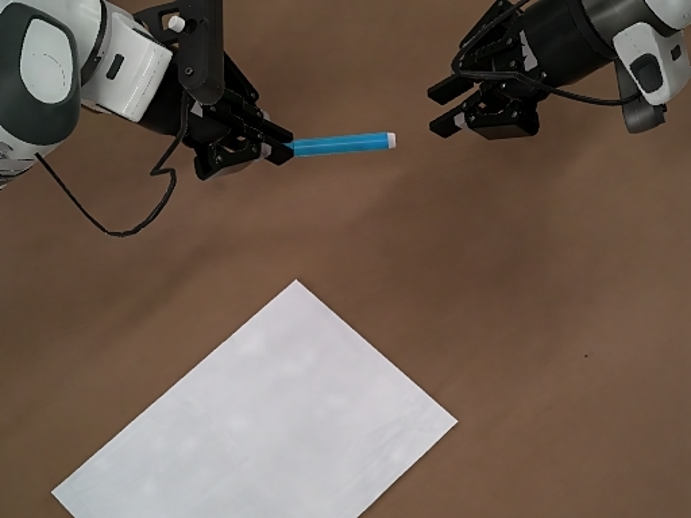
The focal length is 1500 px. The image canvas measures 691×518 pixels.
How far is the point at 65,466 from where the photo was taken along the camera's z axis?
133.1 centimetres

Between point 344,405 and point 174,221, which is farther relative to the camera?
point 174,221

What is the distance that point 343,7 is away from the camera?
1.577m

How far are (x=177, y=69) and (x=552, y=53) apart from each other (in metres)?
0.308

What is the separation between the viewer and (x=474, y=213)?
4.708ft

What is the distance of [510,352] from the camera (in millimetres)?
1357

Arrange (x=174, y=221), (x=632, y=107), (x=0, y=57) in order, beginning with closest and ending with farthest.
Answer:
(x=0, y=57), (x=632, y=107), (x=174, y=221)

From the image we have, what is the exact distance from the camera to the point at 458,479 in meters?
1.298

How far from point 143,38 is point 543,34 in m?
0.320

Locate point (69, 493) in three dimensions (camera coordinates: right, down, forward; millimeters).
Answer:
(-242, 206, 1316)

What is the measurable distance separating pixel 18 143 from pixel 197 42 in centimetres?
17.4

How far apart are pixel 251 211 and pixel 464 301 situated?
23.0cm

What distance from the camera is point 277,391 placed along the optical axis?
135.1 cm

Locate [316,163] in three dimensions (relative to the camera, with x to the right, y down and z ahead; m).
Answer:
(-0.029, -0.094, 1.478)

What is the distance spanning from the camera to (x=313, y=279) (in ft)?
4.628

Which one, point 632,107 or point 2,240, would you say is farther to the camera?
point 2,240

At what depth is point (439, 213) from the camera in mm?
1438
